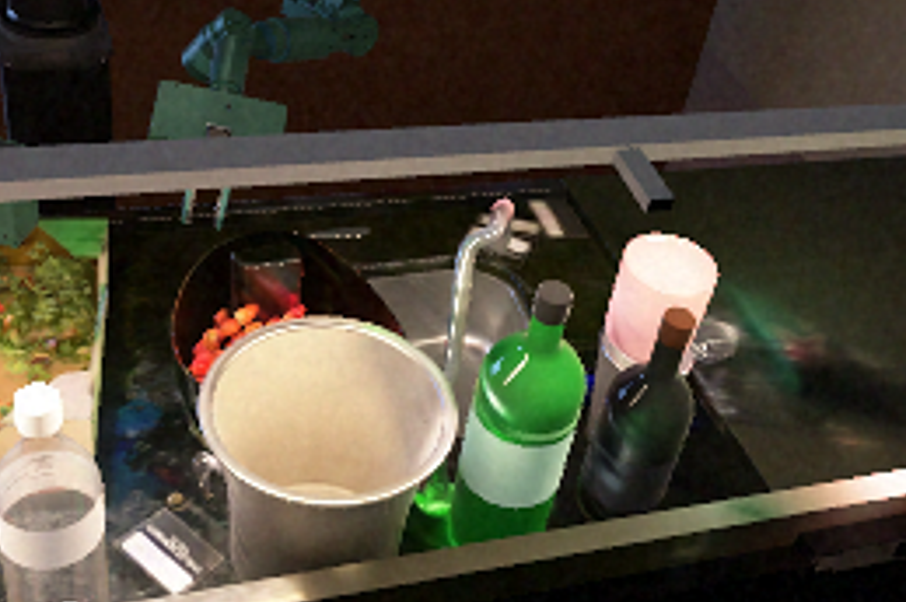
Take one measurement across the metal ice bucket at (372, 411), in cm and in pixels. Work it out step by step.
Real span ≈ 23.5 cm
Opposite edges: (192, 464), (458, 418)
Span in pixels = sqrt((458 - 192)^2 + (464 - 418)^2) = 270 px
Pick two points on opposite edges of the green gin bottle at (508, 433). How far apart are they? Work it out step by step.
Real span ≈ 9.8 cm
Opposite edges: (467, 423), (570, 449)
Span in pixels = sqrt((570 - 467)^2 + (449 - 423)^2) = 106 px
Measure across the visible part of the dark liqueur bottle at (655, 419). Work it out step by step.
Real span ≈ 8.8 cm
Opposite edges: (602, 402), (688, 430)
Span in pixels = sqrt((688 - 602)^2 + (430 - 402)^2) = 90 px
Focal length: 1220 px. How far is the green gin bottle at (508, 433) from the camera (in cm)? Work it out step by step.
Distance from the camera = focal length * real span / span in pixels = 1220 * 9.8 / 106 = 112.8 cm
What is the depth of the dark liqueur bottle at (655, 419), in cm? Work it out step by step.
Distance from the camera = focal length * real span / span in pixels = 1220 * 8.8 / 90 = 119.3 cm
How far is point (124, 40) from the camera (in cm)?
263.7
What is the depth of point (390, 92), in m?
2.94
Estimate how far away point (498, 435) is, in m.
1.10
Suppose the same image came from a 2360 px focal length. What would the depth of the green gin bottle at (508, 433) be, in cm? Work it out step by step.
Distance from the camera = focal length * real span / span in pixels = 2360 * 9.8 / 106 = 218.2 cm
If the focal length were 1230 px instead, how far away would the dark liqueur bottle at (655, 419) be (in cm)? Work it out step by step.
Distance from the camera = focal length * real span / span in pixels = 1230 * 8.8 / 90 = 120.3 cm
